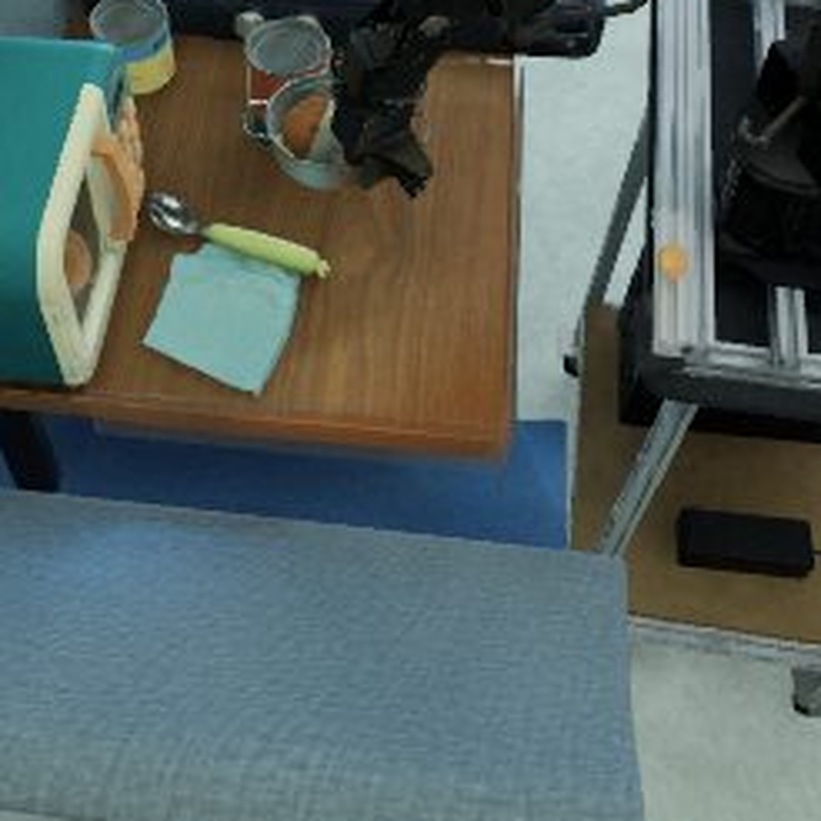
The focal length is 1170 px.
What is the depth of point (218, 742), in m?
0.546
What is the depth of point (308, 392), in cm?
84.3
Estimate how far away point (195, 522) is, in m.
0.764
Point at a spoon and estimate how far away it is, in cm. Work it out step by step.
Pixel: (298, 258)
Edges: (147, 203), (327, 275)
Size in the image = √((327 − 147)² + (275 − 203)²) = 194 px
True size ≈ 15.5 cm
Depth = focal length × true size / size in the image = 1170 × 15.5 / 194 = 93.5 cm
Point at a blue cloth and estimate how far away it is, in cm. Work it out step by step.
Pixel: (215, 302)
Edges: (163, 293), (290, 339)
Size in the image = √((290 − 163)² + (339 − 293)²) = 135 px
True size ≈ 10.4 cm
Depth = focal length × true size / size in the image = 1170 × 10.4 / 135 = 90.1 cm
